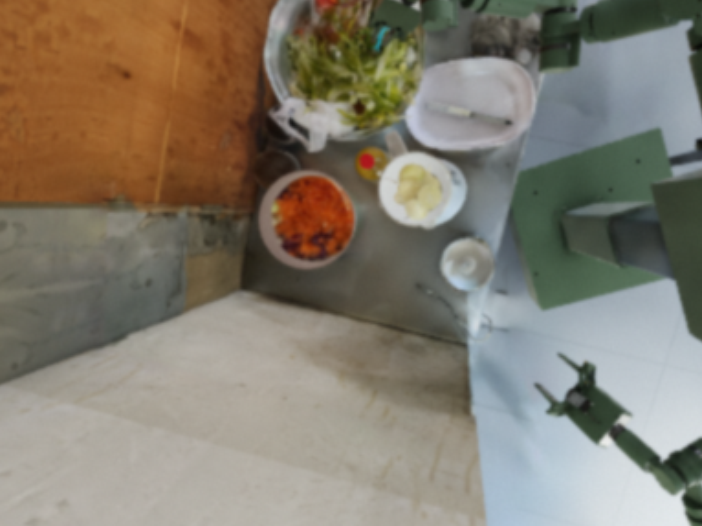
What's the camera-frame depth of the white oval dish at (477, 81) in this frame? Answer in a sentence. The photo places the white oval dish at (477, 81) at a depth of 1.25 m.
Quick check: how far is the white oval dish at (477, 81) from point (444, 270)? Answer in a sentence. A string stretched from the white oval dish at (477, 81) to point (444, 270) would measure 0.51 m.
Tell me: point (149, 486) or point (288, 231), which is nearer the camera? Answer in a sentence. For point (149, 486) versus point (288, 231), closer to the camera is point (149, 486).
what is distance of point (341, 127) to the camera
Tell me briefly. The distance from the camera to point (341, 127) is 1.24 m.
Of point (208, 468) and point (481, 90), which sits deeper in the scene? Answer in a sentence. Of point (208, 468) and point (481, 90), the one with the larger depth is point (481, 90).
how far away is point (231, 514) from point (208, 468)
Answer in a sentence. The segment joining point (208, 468) and point (231, 514) has a length of 0.09 m.
